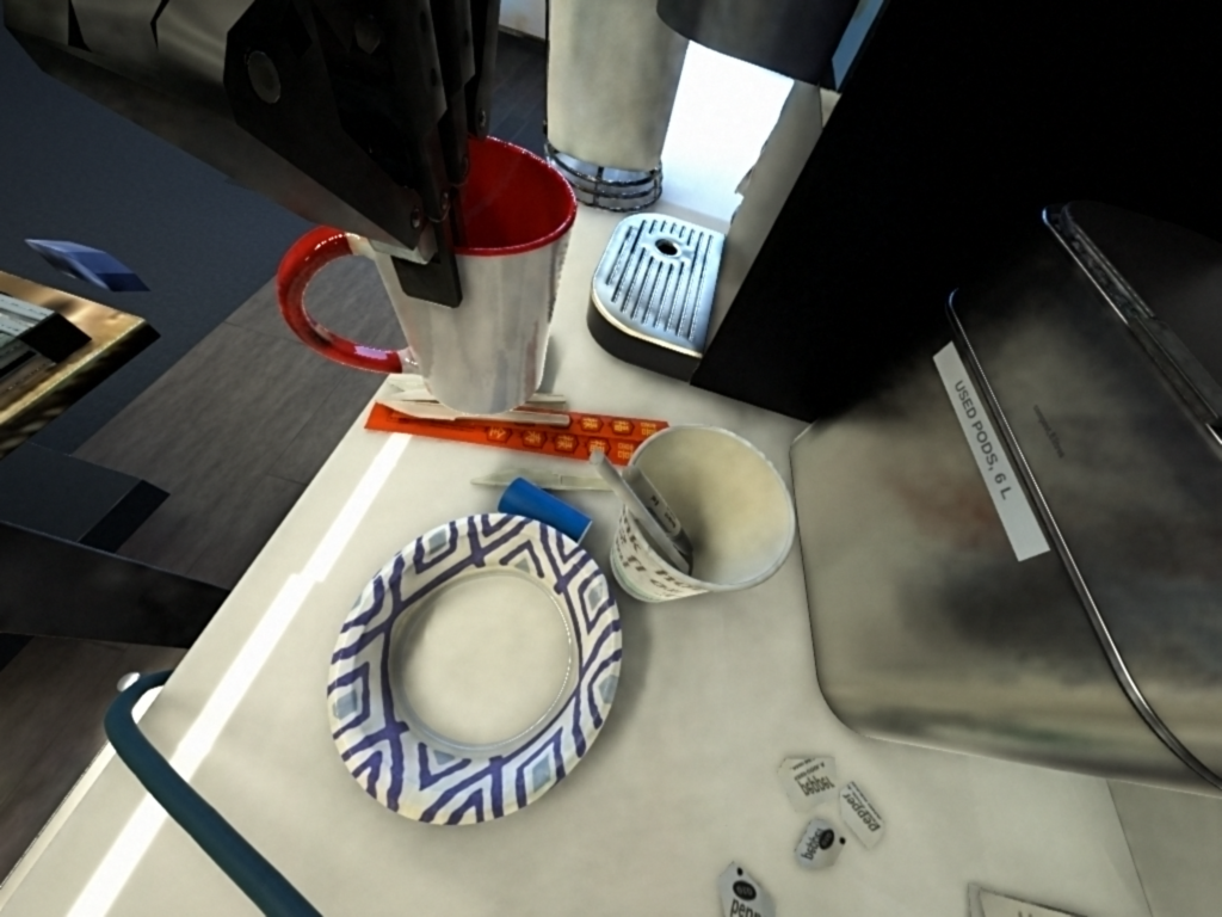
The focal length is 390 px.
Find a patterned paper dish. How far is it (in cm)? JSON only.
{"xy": [442, 681], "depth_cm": 23.3}
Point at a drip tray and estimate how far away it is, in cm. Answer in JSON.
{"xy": [637, 277], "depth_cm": 38.5}
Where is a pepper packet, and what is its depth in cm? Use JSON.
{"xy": [827, 839], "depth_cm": 22.5}
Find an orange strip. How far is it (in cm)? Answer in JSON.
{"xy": [637, 431], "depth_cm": 33.8}
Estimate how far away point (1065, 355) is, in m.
0.163
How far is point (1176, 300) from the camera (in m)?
0.153
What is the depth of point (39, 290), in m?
0.446
